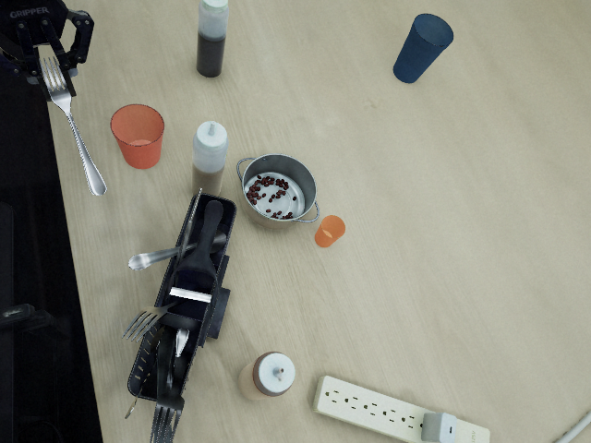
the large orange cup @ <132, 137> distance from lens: 27.0 inches
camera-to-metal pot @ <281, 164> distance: 28.0 inches
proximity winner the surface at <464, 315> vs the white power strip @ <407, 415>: The white power strip @ <407, 415>
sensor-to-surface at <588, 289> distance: 31.5 inches
